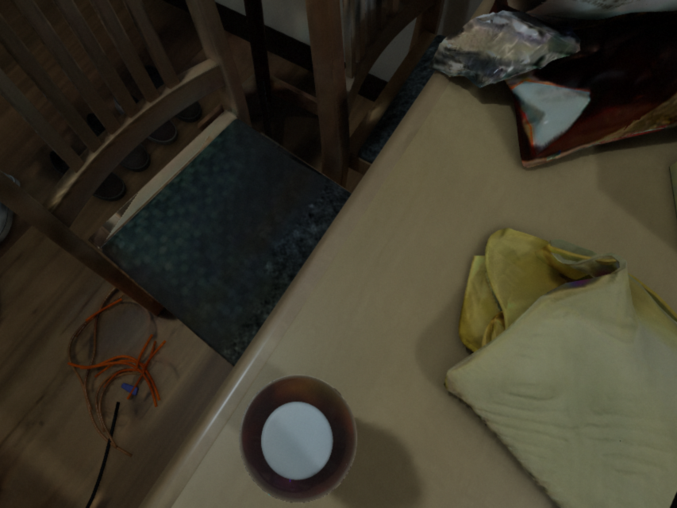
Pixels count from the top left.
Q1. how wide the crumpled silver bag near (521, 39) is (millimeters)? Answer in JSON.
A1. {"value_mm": 70}

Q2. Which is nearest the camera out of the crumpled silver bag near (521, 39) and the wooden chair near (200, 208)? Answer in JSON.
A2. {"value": "crumpled silver bag"}

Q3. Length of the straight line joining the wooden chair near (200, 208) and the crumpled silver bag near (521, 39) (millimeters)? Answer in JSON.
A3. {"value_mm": 553}

